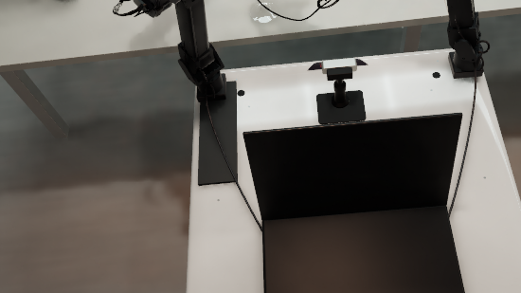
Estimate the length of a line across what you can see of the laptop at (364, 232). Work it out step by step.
True span ≈ 37.8 cm
Edge pixels: (262, 241), (450, 225)
Apparent span = sqrt((450 - 262)^2 + (241 - 225)^2) = 189 px
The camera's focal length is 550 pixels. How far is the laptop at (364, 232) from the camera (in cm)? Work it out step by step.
Depth = focal length * true span / apparent span = 550 * 37.8 / 189 = 110.0 cm
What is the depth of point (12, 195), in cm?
208.3
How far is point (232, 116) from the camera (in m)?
1.277
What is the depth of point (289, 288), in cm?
105.3
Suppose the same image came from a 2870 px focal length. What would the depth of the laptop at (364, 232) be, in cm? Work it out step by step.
Depth = focal length * true span / apparent span = 2870 * 37.8 / 189 = 574.0 cm
